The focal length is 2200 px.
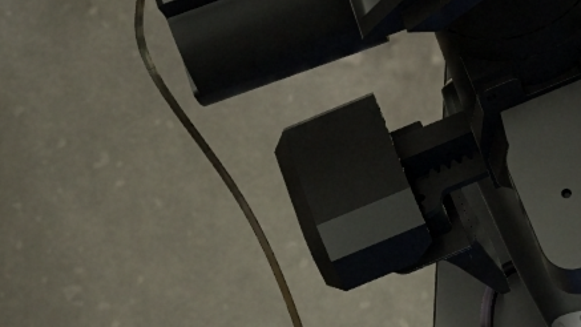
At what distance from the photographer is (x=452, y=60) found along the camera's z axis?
695 mm

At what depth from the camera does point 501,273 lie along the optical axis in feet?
2.582

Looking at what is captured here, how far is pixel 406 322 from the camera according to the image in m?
1.747

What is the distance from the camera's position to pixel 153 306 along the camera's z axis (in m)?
1.778

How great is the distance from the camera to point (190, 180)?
179.9 centimetres

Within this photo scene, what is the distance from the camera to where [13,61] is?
184.4 centimetres

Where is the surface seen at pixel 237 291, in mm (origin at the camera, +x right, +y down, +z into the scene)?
(-43, 103, 1771)

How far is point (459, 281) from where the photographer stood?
945 millimetres

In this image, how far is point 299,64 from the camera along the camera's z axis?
0.661 m

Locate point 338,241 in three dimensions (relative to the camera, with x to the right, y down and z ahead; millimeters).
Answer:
(16, 25, 720)

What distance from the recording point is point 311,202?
2.381ft

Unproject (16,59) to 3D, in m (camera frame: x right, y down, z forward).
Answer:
(-0.227, -0.086, 1.844)
